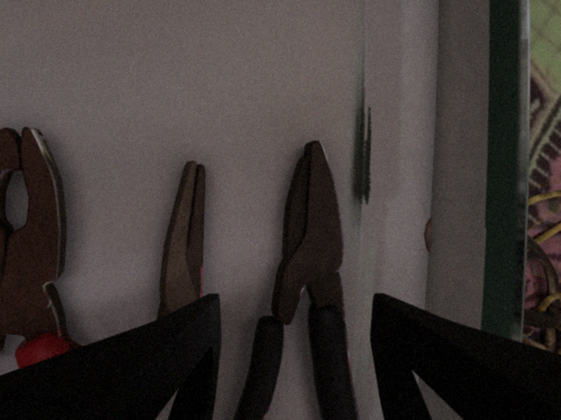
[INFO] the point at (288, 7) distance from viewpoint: 20.3 centimetres
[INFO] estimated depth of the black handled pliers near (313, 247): 19.1 centimetres
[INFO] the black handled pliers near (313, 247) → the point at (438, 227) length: 6.6 centimetres
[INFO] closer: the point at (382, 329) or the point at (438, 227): the point at (382, 329)
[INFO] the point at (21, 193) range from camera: 17.8 centimetres
